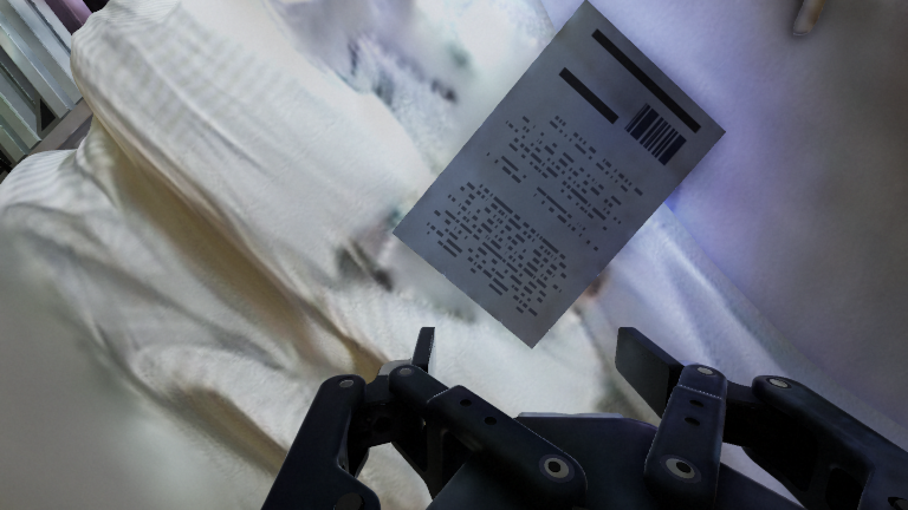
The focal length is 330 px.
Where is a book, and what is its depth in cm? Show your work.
Position in the image: (566, 113)
Opposite edges: (465, 293), (656, 65)
Apparent span = √((656 − 465)² + (293 − 65)²) = 297 px
Real span ≈ 19.6 cm
Depth = focal length × real span ÷ apparent span = 330 × 19.6 ÷ 297 = 21.8 cm
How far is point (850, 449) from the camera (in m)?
0.078
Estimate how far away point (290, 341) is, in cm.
27.4
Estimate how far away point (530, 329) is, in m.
0.227
